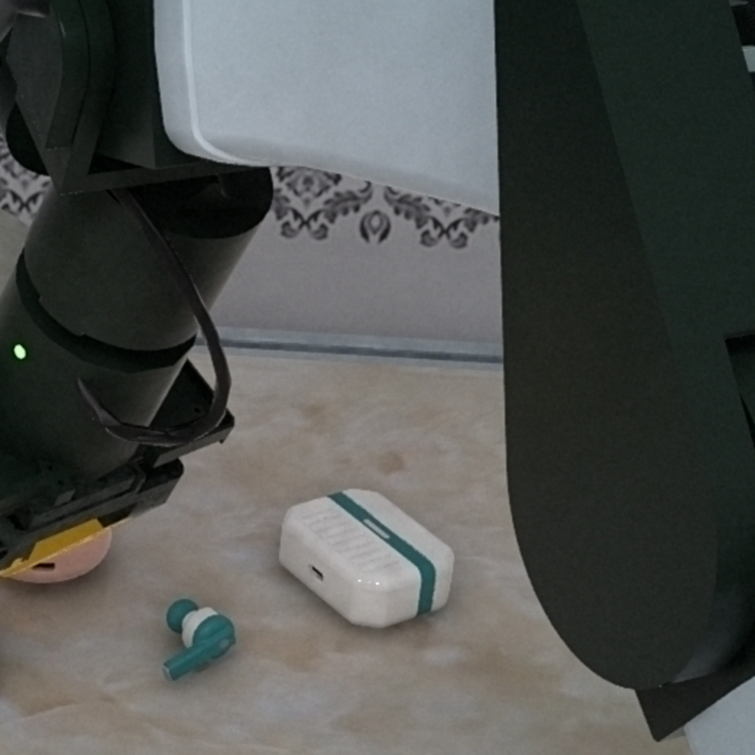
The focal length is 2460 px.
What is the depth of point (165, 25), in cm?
58.0
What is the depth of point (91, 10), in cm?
60.0
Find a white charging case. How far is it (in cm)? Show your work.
Position in the image: (342, 561)
Edges: (296, 504), (433, 610)
Size in pixels = sqrt((433 - 296)**2 + (610 - 504)**2) = 173 px
True size ~ 6.4 cm
Depth = focal length * true size / size in pixels = 2460 * 6.4 / 173 = 91.0 cm
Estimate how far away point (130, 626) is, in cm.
86.2
